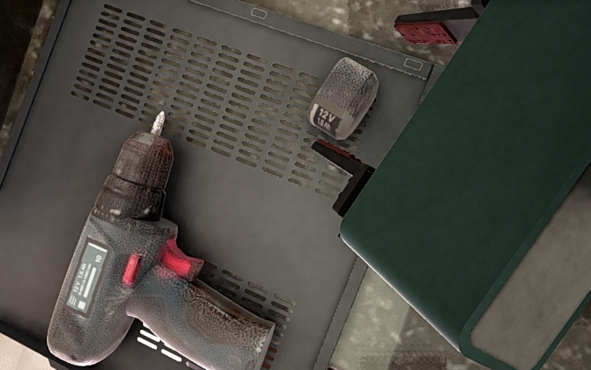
1. Guess how far the cordless drill at x=149, y=268 is from the lens. Give it in centimetres. Tell me briefly.
Depth: 31.2 cm.
2. Guess how far the surface at x=240, y=34 is from the lens. Give it in centimetres. Tell me briefly.
Depth: 35.3 cm.
3. Guess how far the surface at x=322, y=63 is from the lens. Give it in centimetres. Tell me briefly.
Depth: 34.0 cm.
4. Guess how far the dark grey side panel at x=40, y=163 is from the lens. Give it in centimetres. Tell me briefly.
Depth: 38.0 cm.
5. Guess how far the surface at x=405, y=227 is from the lens. Give it in centimetres. Tell me briefly.
Depth: 14.4 cm.
6. Guess how far the surface at x=221, y=267 is from the lens. Give it in centimetres. Tell me briefly.
Depth: 34.7 cm.
7. Give me the range from the camera to the surface at x=98, y=166. Give it in centimetres. Answer in a sentence.
The surface at x=98, y=166 sits about 37.0 cm away.
8. Camera-to-surface at x=107, y=264 range? Give it in centimetres. Tell me briefly.
Around 30.6 cm.
